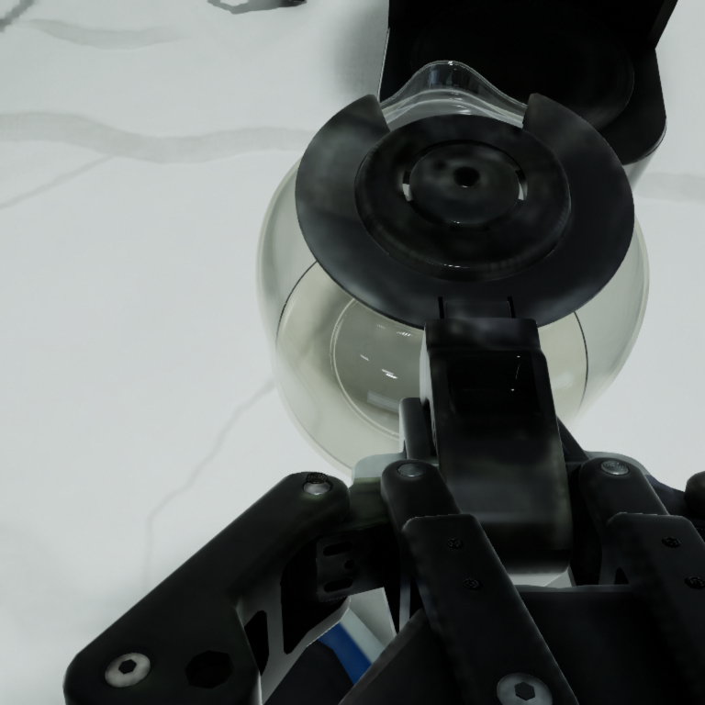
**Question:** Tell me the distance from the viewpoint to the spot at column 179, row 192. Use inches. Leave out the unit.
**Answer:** 13.7

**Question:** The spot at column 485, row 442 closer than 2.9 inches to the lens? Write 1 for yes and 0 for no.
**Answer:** 0

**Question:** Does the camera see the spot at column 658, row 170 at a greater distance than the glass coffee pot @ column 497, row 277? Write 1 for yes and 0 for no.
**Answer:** 1

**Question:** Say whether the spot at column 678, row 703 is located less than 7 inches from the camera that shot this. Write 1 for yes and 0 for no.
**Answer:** 1

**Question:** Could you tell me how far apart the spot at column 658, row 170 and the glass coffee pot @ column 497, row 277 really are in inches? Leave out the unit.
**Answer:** 9.5

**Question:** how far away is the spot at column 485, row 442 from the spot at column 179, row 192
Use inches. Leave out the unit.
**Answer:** 10.6

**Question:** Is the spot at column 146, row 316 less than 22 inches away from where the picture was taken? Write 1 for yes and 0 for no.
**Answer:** 1

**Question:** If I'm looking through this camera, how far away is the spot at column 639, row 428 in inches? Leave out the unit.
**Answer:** 11.1

